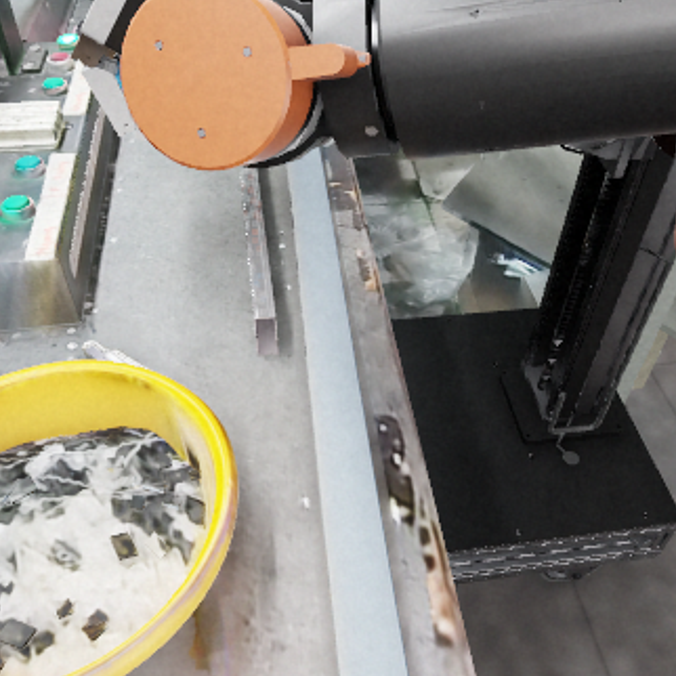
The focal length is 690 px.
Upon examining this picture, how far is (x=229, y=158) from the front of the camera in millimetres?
335

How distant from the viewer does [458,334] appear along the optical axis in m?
1.432

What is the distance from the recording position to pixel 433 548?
19.97 inches

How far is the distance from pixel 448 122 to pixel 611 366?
3.178ft

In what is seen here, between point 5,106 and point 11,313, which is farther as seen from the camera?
point 5,106

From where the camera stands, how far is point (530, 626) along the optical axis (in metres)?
1.396

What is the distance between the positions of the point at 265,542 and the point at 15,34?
695 millimetres

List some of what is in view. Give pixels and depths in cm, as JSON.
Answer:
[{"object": "silver rectangular block", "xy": [22, 129], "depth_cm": 70.0}]

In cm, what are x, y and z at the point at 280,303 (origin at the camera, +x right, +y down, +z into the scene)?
(-5.6, -3.4, 68.1)

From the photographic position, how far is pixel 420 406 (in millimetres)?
1305

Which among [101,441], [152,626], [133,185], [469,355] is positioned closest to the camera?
[152,626]

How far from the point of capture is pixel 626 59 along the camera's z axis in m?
0.299

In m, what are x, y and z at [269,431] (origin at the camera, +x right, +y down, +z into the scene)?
(-0.056, 0.076, 0.577)

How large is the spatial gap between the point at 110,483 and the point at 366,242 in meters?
0.371

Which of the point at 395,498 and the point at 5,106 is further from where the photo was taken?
the point at 5,106

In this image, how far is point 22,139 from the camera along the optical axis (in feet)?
2.322

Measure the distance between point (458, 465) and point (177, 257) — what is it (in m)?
0.691

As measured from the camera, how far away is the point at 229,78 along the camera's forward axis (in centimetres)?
32.3
